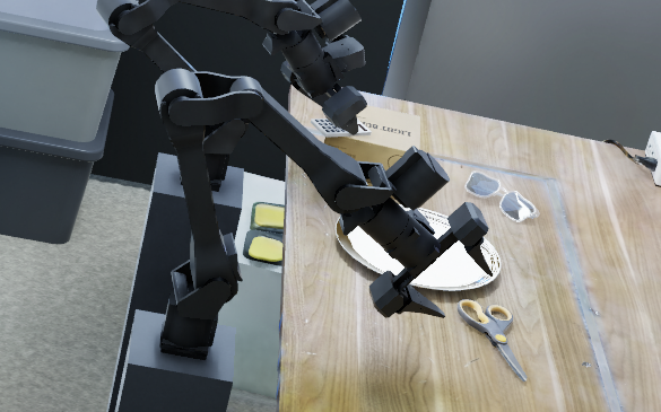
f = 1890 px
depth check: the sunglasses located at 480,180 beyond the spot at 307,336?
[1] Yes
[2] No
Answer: [1]
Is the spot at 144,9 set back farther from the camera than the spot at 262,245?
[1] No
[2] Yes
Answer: [1]
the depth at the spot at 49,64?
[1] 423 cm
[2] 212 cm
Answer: [1]
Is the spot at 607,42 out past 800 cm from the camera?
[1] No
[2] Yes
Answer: [1]
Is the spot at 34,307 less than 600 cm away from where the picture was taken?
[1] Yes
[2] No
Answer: [1]
